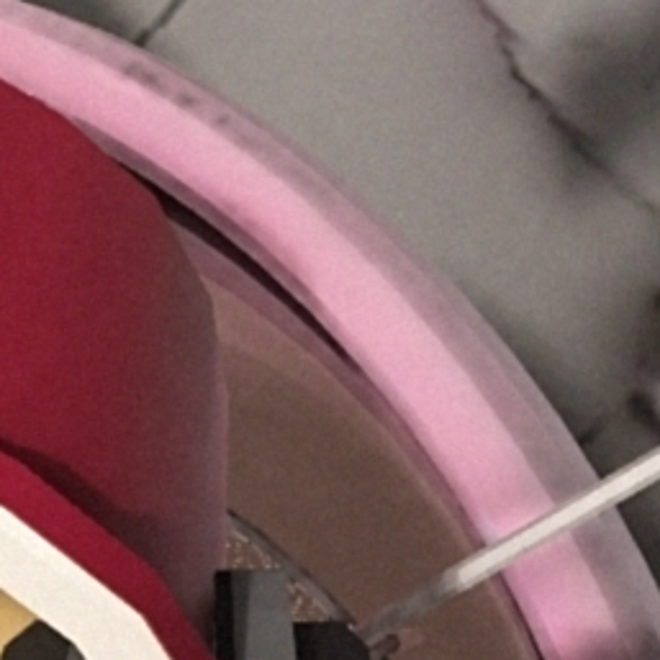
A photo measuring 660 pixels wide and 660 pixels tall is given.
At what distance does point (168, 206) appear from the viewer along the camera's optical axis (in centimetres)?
29.7

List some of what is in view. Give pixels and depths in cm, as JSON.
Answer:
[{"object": "wire frying basket", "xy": [594, 502], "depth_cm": 23.8}]

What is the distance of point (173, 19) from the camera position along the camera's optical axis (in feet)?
4.130

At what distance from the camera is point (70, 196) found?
158 mm

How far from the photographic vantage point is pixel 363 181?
1210 millimetres

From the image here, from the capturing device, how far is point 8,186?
0.153m

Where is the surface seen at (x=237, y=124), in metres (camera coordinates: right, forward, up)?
(-0.014, 0.269, 0.031)

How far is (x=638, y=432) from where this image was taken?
114.7 centimetres

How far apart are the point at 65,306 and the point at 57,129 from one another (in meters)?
0.024

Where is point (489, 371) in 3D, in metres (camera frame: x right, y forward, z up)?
(0.023, 0.255, -0.006)

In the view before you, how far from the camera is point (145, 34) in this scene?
126.5 centimetres

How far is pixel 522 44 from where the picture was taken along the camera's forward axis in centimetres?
118.3
